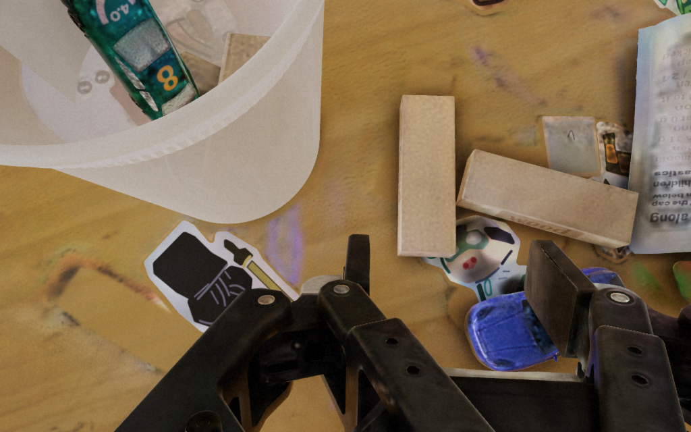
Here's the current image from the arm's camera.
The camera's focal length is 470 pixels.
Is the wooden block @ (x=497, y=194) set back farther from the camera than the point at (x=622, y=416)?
Yes
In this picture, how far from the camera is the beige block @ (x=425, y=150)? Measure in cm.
21.8 cm
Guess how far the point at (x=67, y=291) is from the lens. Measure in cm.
22.3 cm
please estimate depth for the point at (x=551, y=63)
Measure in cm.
24.3 cm
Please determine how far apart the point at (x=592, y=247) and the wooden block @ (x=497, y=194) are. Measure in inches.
2.1 in
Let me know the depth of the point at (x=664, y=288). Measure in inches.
8.6 in
